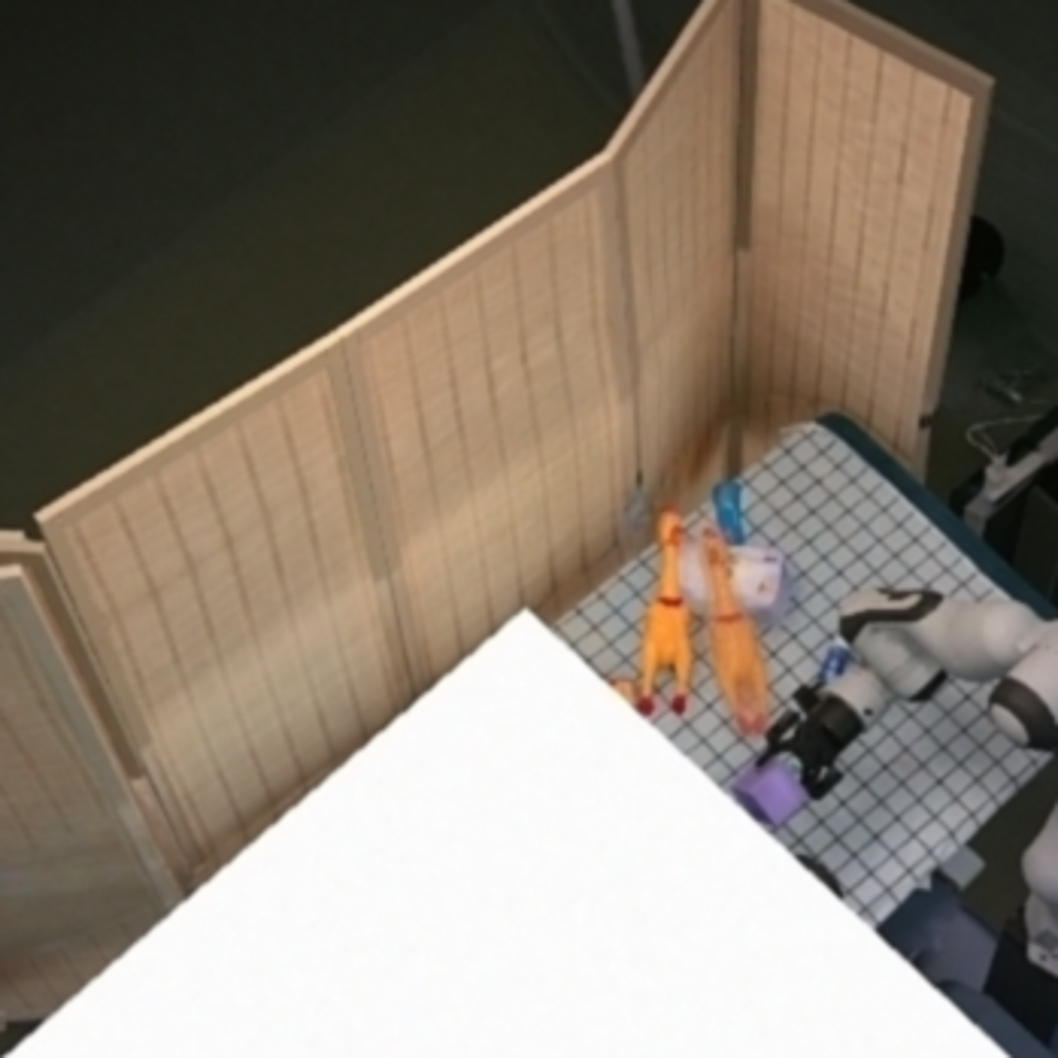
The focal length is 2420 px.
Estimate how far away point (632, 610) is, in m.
4.020
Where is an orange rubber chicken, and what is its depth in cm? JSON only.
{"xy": [671, 647], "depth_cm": 390.2}
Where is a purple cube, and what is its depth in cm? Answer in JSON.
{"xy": [771, 807], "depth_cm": 354.2}
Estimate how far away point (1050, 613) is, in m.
3.979
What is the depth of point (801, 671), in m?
3.949
